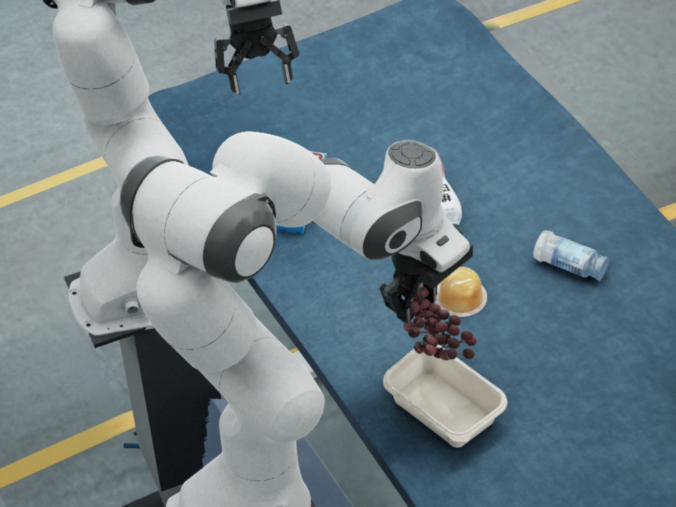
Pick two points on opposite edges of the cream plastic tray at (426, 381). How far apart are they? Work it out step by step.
Real size: about 11.8 cm
Opposite edges: (421, 422), (465, 364)
Size in pixels = sqrt((465 - 421)^2 + (422 - 364)^2) = 73 px
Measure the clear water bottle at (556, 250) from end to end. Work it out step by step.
Real size: about 9.2 cm
Opposite edges: (536, 242), (584, 262)
Size in pixels = sqrt((584 - 536)^2 + (262 - 242)^2) = 52 px
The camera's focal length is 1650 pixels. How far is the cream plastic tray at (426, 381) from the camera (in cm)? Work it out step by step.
Distance from the camera = focal length * real size / size in pixels = 1650 * 11.8 / 73 = 266.7 cm
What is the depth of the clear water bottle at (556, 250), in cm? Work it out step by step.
Distance from the camera = focal length * real size / size in pixels = 1650 * 9.2 / 52 = 291.9 cm
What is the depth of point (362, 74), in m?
3.242
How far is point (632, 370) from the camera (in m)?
2.718
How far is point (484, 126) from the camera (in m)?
3.130
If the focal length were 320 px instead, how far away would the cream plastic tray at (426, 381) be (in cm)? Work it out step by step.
Distance from the camera = focal length * real size / size in pixels = 320 * 11.8 / 73 = 51.7 cm
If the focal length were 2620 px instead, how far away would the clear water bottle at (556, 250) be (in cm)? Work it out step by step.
Distance from the camera = focal length * real size / size in pixels = 2620 * 9.2 / 52 = 463.5 cm
